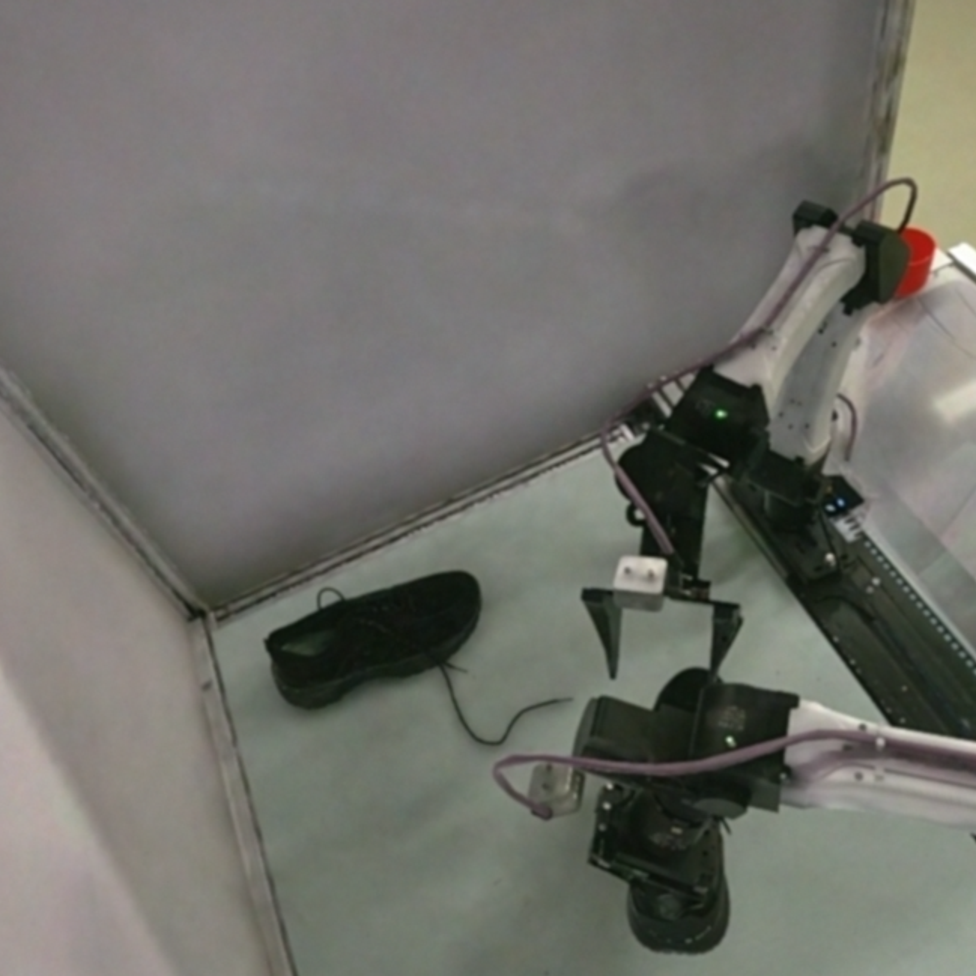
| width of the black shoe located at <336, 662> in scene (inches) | 4.5 |
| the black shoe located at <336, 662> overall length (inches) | 10.7 |
